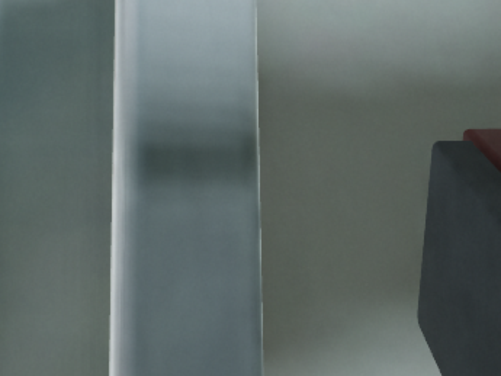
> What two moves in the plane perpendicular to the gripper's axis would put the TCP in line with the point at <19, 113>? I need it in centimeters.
3.3 to the left and 1.2 down
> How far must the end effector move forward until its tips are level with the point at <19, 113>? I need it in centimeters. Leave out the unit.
7.3
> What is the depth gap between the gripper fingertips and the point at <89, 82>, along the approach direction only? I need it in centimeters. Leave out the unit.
7.6
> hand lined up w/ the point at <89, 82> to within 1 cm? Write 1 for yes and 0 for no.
0
